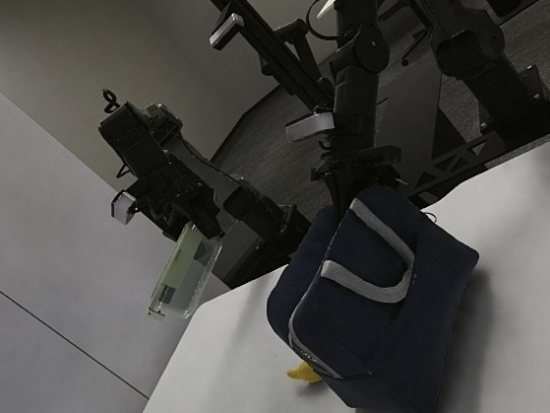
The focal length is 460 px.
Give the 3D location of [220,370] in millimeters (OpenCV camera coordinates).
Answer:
(-109, 331, 934)

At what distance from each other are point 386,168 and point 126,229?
0.71 m

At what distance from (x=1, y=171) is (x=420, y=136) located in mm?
1009

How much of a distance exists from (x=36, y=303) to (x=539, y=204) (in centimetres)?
99.2

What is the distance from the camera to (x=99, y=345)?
1073 millimetres

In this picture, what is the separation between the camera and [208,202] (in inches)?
25.48

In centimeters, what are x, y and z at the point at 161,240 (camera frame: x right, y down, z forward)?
(-32.3, 9.8, 131.3)

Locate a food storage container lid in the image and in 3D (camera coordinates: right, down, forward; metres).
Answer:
(191, 240), at (-0.115, 0.046, 0.631)

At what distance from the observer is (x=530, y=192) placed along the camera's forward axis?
0.64m

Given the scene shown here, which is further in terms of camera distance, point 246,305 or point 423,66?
point 423,66

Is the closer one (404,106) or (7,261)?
(7,261)

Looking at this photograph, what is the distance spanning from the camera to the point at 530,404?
0.44 metres

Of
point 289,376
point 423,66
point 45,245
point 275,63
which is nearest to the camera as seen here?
point 289,376

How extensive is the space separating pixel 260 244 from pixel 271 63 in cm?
45.7

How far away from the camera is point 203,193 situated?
64.4 cm

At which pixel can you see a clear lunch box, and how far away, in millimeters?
[172,307], 612 millimeters

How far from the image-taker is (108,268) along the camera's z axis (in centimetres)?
116.7

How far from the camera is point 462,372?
52.3 centimetres

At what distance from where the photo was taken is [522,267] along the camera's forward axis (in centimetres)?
56.4
